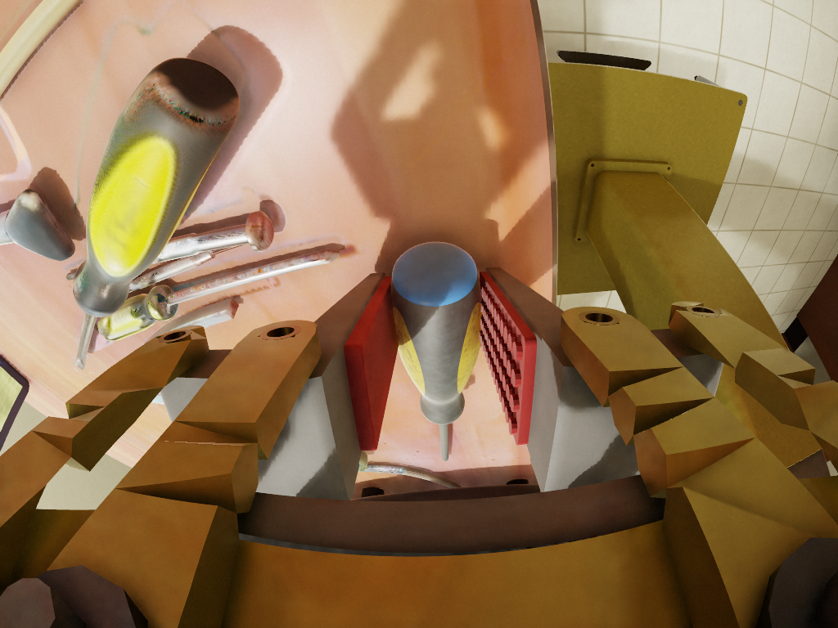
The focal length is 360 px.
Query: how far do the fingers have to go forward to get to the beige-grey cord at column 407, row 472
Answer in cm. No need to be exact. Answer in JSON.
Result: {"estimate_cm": 11}
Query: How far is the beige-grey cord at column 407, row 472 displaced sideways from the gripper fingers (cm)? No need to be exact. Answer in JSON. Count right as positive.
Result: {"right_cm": -2}
